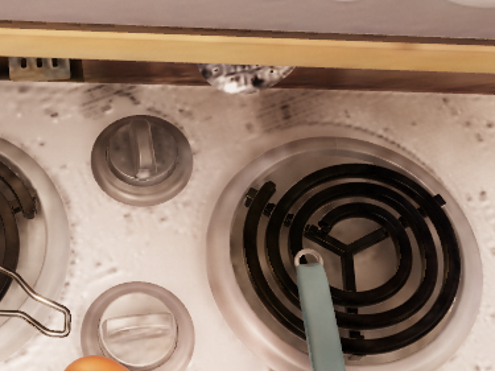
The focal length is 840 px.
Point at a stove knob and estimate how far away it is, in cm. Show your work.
Pixel: (143, 322)
Endpoints: (104, 310), (172, 351)
Apparent span = sqrt((172 - 104)**2 + (351 - 310)**2) = 79 px
True span ~ 3.7 cm
Distance from the camera = focal length * true span / apparent span = 840 * 3.7 / 79 = 39.3 cm
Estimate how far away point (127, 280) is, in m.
0.41
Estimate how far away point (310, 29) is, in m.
0.18
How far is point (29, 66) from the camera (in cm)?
42.3
